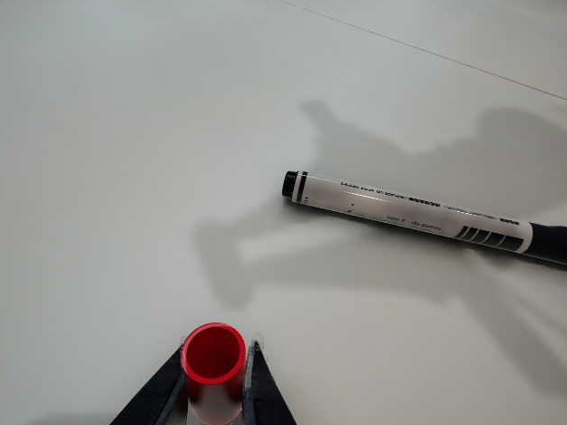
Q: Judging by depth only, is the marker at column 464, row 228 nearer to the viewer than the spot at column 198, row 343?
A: no
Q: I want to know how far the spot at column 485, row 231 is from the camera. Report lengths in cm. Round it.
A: 16 centimeters
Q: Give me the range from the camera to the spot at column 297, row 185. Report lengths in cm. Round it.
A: 17 centimeters
